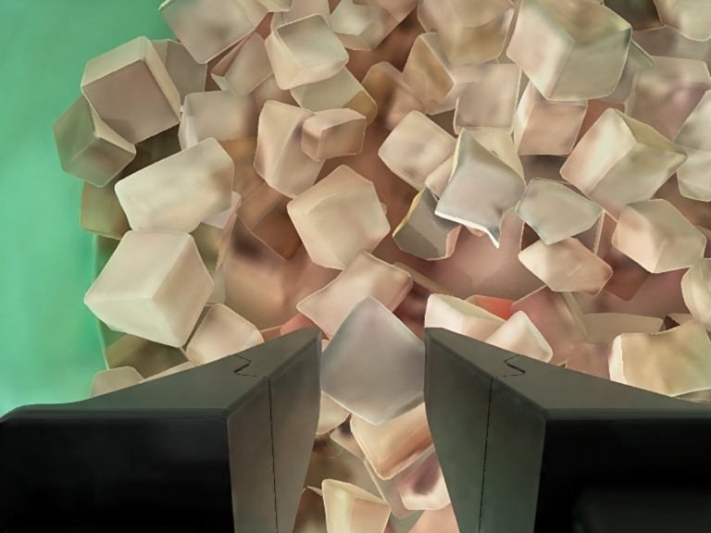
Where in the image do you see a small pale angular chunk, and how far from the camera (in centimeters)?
(569,214), 20.9 centimeters

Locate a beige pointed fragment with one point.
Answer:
(481, 201)

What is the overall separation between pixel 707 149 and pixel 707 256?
3.8 cm

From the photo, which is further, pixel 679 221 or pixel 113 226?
pixel 113 226

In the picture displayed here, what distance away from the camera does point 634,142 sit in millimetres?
204

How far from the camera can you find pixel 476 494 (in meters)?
0.116

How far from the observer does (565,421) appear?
85 millimetres

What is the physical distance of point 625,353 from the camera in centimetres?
20.0

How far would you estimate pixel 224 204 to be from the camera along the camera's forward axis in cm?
25.0

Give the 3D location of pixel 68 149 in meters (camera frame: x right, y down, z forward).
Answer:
(-0.088, -0.036, 0.237)

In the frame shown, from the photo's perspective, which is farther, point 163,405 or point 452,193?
point 452,193

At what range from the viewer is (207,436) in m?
0.086

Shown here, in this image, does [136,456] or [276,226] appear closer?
[136,456]

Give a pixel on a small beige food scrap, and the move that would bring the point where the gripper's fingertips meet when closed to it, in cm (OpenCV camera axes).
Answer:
(428, 241), offset (1.8, -2.4, 7.6)

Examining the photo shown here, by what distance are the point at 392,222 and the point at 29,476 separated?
0.578ft

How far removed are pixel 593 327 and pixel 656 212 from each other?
0.039m

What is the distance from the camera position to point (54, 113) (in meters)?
0.257

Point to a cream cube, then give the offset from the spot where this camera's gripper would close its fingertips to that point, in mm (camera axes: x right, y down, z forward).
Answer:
(164, 281), offset (-58, -12, 55)

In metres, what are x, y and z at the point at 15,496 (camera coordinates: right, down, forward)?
(-0.040, 0.027, 0.089)

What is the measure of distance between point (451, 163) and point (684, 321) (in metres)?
0.084

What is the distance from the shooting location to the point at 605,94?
0.741 feet
